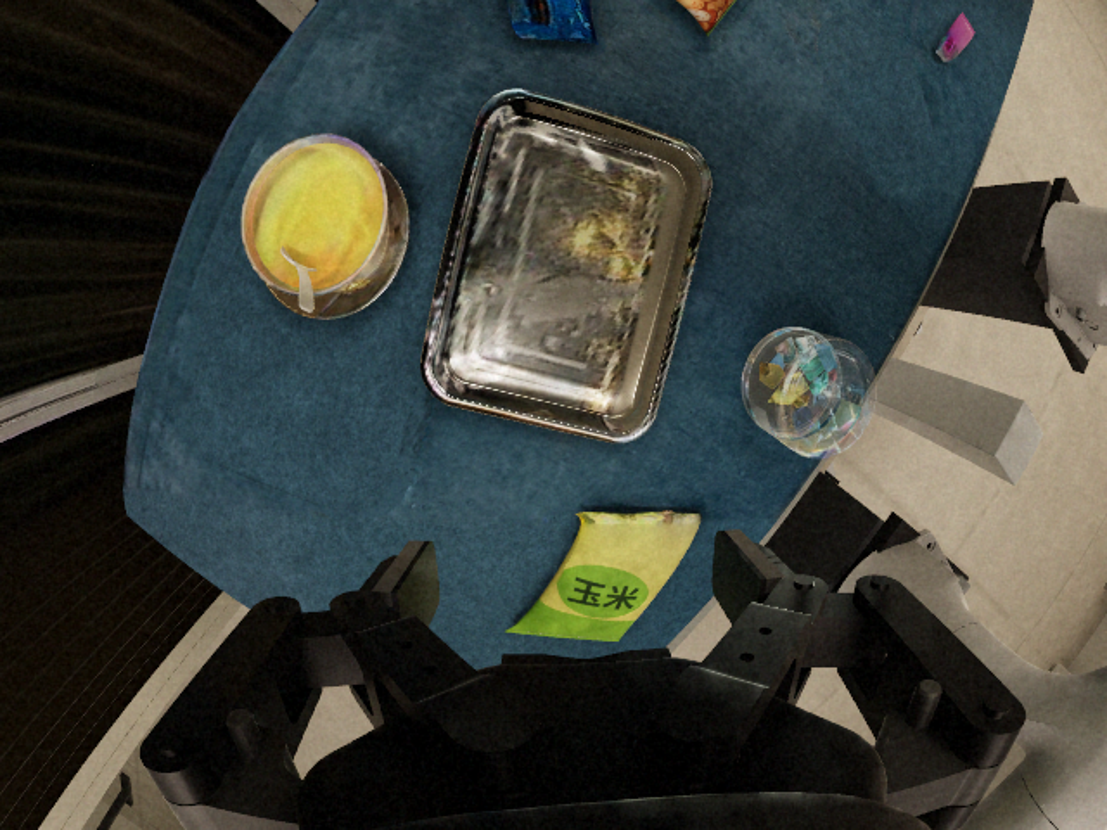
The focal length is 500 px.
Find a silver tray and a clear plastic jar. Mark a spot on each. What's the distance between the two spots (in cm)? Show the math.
Silver tray: pixel (599, 211), depth ≈ 37.1 cm
Clear plastic jar: pixel (832, 407), depth ≈ 35.2 cm
Difference across the image ≈ 24.1 cm
Depth difference = 37.1 - 35.2 = 1.9 cm
Straight-line distance = √(difference across the image² + depth difference²) = √(24.1² + 1.9²) = 24.2 cm
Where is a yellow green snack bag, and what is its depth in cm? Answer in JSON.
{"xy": [609, 590], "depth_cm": 42.7}
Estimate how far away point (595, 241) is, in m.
0.377
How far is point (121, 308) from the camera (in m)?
0.471
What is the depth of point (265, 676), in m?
0.073
